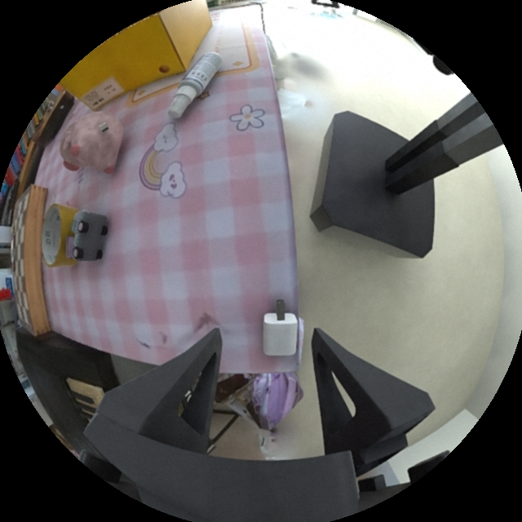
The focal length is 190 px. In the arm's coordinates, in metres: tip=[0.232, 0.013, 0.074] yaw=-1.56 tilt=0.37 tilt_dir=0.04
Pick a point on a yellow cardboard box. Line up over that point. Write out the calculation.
Yellow cardboard box: at (183, 65)
Where the gripper would land: (267, 311)
Gap right in the image ≈ -0.114 m
Gap up in the image ≈ 0.322 m
Image right, in the arm's axes = (cos(yaw), sin(yaw)) = (cos(-1.56), sin(-1.56)) = (0.011, -1.000)
Image up, in the arm's axes = (-sin(yaw), cos(yaw)) = (1.000, 0.011)
Move = gap right × image right + gap up × image up = -0.114 × (0.011, -1.000) + 0.322 × (1.000, 0.011) = (0.321, 0.118) m
Goal = tip + move = (0.232, 0.013) + (0.321, 0.118) = (0.553, 0.131) m
Distance to move = √(0.321² + 0.118²) = 0.342 m
Already lined up (within 0.02 m)? 0.342 ≥ 0.02, so no
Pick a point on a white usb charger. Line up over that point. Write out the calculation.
White usb charger: at (280, 342)
Where the gripper would land: (267, 311)
Gap right in the image ≈ 0.010 m
Gap up in the image ≈ -0.018 m
Image right, in the arm's axes = (cos(yaw), sin(yaw)) = (cos(-1.56), sin(-1.56)) = (0.011, -1.000)
Image up, in the arm's axes = (-sin(yaw), cos(yaw)) = (1.000, 0.011)
Move = gap right × image right + gap up × image up = 0.010 × (0.011, -1.000) + (-0.018) × (1.000, 0.011) = (-0.018, -0.010) m
Goal = tip + move = (0.232, 0.013) + (-0.018, -0.010) = (0.214, 0.003) m
Distance to move = √((-0.018)² + (-0.010)²) = 0.021 m
Already lined up (within 0.02 m)? 0.021 ≥ 0.02, so no
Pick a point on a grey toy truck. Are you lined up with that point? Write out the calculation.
Grey toy truck: at (83, 230)
Where the gripper would land: (267, 311)
Gap right in the image ≈ -0.184 m
Gap up in the image ≈ 0.076 m
Image right, in the arm's axes = (cos(yaw), sin(yaw)) = (cos(-1.56), sin(-1.56)) = (0.011, -1.000)
Image up, in the arm's axes = (-sin(yaw), cos(yaw)) = (1.000, 0.011)
Move = gap right × image right + gap up × image up = -0.184 × (0.011, -1.000) + 0.076 × (1.000, 0.011) = (0.074, 0.185) m
Goal = tip + move = (0.232, 0.013) + (0.074, 0.185) = (0.306, 0.198) m
Distance to move = √(0.074² + 0.185²) = 0.199 m
Lined up (within 0.02 m)? 0.199 ≥ 0.02, so no
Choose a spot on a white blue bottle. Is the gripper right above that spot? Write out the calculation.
White blue bottle: at (196, 84)
Where the gripper would land: (267, 311)
Gap right in the image ≈ -0.075 m
Gap up in the image ≈ 0.241 m
Image right, in the arm's axes = (cos(yaw), sin(yaw)) = (cos(-1.56), sin(-1.56)) = (0.011, -1.000)
Image up, in the arm's axes = (-sin(yaw), cos(yaw)) = (1.000, 0.011)
Move = gap right × image right + gap up × image up = -0.075 × (0.011, -1.000) + 0.241 × (1.000, 0.011) = (0.240, 0.078) m
Goal = tip + move = (0.232, 0.013) + (0.240, 0.078) = (0.472, 0.091) m
Distance to move = √(0.240² + 0.078²) = 0.252 m
Lined up (within 0.02 m)? 0.252 ≥ 0.02, so no
